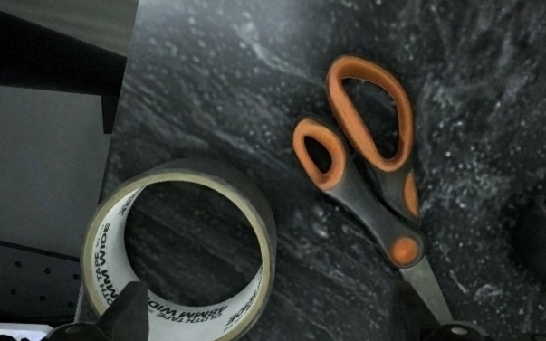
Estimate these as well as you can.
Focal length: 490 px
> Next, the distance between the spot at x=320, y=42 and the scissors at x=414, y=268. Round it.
13 cm.
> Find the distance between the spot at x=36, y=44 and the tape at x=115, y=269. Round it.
11 cm.
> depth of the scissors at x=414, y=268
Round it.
26 cm.
